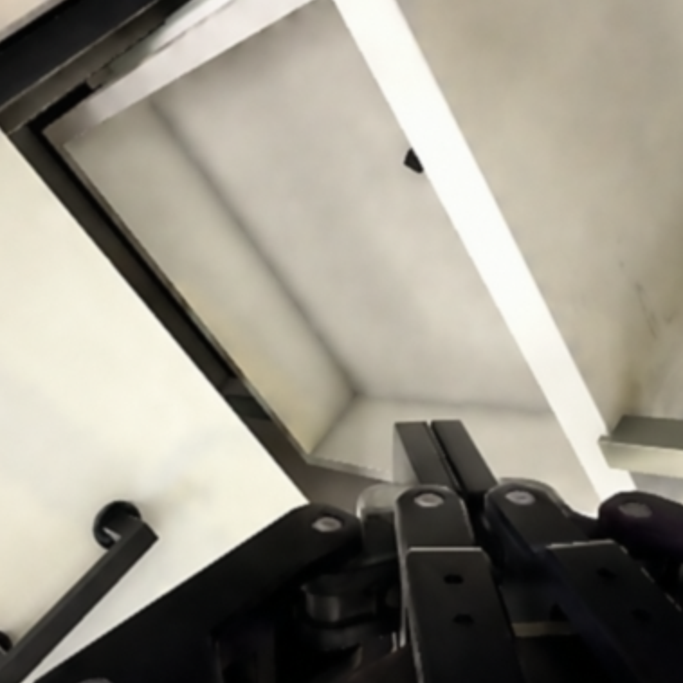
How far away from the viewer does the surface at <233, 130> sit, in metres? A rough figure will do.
0.45m
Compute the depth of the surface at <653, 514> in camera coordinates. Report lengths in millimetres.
122mm
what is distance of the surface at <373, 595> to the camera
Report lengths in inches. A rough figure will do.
5in
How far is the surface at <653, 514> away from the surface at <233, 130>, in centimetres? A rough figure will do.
38cm
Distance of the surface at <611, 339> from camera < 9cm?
no
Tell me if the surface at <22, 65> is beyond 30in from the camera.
no
